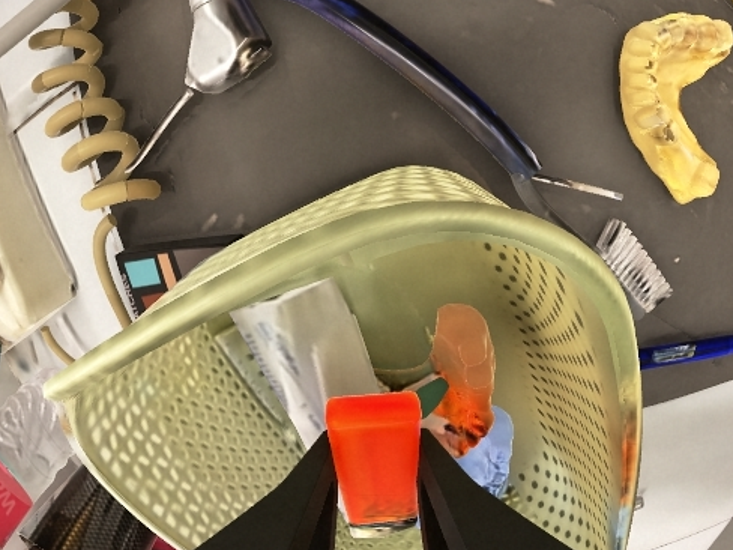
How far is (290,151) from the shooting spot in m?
0.128

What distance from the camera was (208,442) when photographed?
11.2cm

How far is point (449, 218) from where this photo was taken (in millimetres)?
38

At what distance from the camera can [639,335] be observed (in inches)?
5.33

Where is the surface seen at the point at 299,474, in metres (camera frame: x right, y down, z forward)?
(-0.015, 0.042, 0.074)

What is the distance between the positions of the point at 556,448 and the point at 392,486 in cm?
8.1

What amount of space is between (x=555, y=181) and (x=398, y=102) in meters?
0.058

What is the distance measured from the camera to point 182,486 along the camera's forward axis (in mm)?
96

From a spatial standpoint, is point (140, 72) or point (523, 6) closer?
point (523, 6)

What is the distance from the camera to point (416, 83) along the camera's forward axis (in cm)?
10.6

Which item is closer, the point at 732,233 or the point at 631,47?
the point at 631,47

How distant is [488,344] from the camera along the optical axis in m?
0.132

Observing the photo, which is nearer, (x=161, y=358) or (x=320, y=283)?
(x=161, y=358)

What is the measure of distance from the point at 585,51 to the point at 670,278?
0.096 metres

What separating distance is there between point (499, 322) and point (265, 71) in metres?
0.123

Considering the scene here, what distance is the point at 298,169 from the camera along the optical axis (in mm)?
130

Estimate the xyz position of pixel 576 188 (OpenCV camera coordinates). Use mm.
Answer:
(72, -31, 117)
